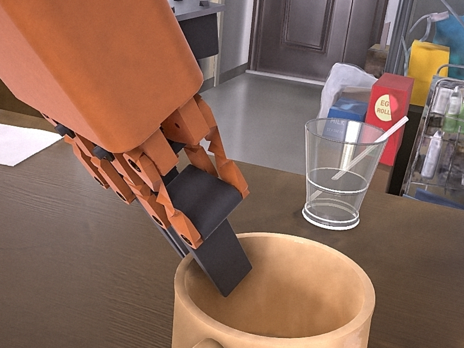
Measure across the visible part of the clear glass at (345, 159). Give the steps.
Physical size ≈ 12.2 cm
Opposite edges: (343, 229), (347, 119)
Size in the image = √((347 − 343)² + (229 − 119)²) = 110 px
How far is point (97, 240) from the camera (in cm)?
48.7
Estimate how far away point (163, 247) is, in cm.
48.5
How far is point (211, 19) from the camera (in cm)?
19.2
